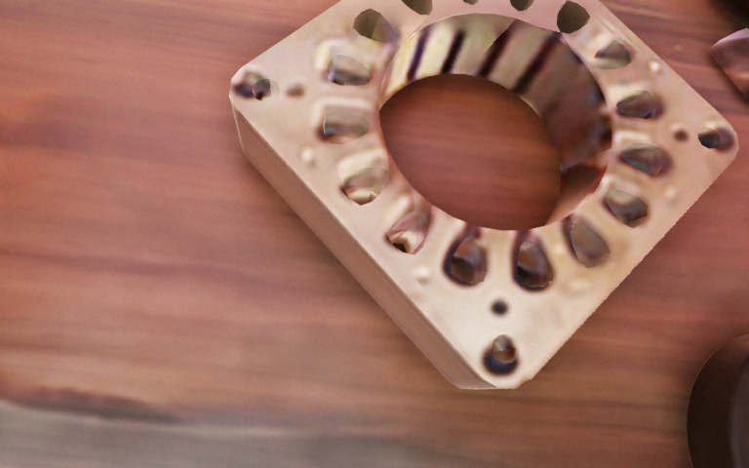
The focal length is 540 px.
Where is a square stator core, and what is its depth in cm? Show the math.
Location: (293, 95)
Edge pixels: (329, 8), (621, 282)
Span in pixels = √((621 - 329)² + (282 - 8)²) = 400 px
True span ≈ 7.5 cm
Distance = focal length × true span / span in pixels = 540 × 7.5 / 400 = 10.1 cm
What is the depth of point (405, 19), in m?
0.107
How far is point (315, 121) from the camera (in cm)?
9.8
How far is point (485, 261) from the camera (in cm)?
9.6
